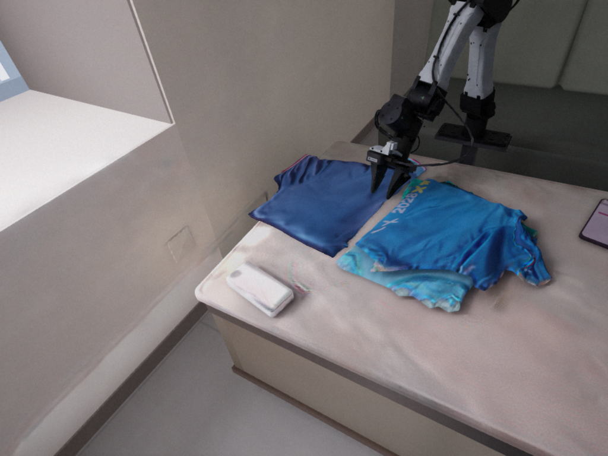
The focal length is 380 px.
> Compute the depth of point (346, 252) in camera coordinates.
87 centimetres
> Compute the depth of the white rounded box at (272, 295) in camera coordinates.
77 centimetres
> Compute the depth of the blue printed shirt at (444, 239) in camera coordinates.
82 centimetres
